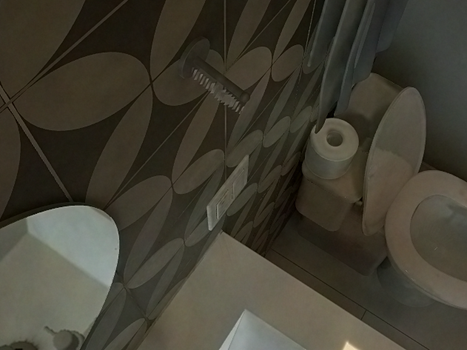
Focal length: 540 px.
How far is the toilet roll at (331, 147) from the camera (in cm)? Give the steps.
Real size ≈ 15.4 cm
Endpoints: (321, 178), (341, 119)
Apparent size = √((341 - 321)² + (178 - 119)²) = 62 px
Distance from the camera = focal length × real size / apparent size = 540 × 15.4 / 62 = 134.1 cm
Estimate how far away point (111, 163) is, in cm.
49.0
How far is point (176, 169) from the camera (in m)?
0.65
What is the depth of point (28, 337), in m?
0.50
